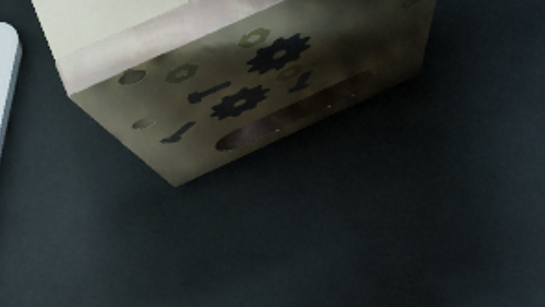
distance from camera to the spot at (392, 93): 33.3 centimeters
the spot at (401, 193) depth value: 32.0 centimeters
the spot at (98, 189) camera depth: 33.8 centimeters
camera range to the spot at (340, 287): 31.3 centimeters
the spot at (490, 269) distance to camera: 30.7 centimeters
